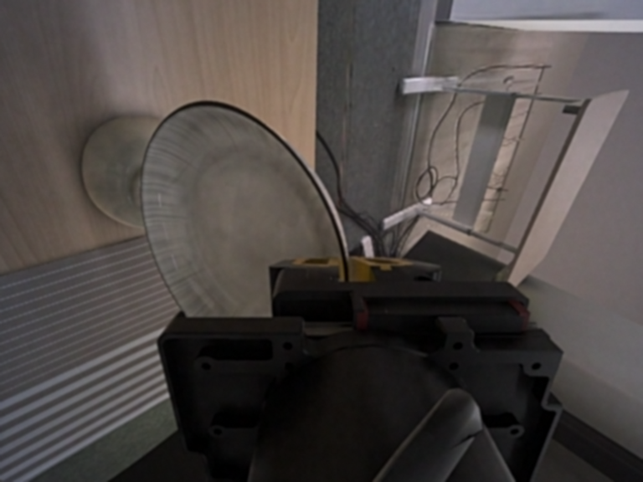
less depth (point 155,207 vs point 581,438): point 155,207
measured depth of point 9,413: 355 mm
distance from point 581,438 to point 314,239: 1352 mm
